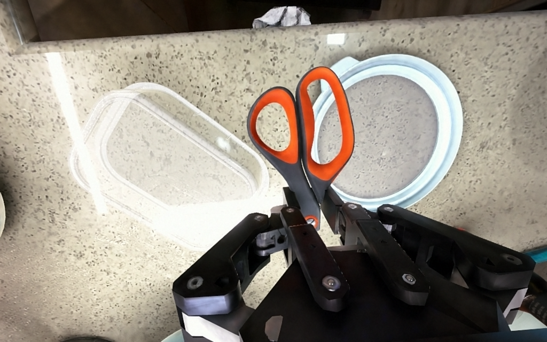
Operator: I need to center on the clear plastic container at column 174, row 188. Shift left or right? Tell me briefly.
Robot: Left.
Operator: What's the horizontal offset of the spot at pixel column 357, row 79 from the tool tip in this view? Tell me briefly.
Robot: My estimate is 7.3 cm right.
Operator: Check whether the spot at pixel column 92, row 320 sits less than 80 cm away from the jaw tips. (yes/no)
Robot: Yes
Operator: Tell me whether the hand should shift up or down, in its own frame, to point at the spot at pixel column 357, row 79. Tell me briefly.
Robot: The gripper should go up.
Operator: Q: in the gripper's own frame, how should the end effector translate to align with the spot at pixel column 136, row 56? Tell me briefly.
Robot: 16.6 cm left and 11.9 cm up in the gripper frame.
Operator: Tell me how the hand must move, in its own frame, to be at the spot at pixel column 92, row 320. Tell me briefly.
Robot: It's 29.4 cm left, 23.9 cm down and 9.6 cm forward.
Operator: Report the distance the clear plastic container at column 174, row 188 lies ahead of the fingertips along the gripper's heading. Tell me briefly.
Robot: 4.1 cm or so.
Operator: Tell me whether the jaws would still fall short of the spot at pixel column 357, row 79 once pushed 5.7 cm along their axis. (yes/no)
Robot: Yes
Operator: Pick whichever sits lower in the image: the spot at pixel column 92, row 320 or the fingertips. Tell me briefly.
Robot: The spot at pixel column 92, row 320 is lower in the image.
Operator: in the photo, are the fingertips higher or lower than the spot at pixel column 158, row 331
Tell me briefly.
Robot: The fingertips are higher in the photo.
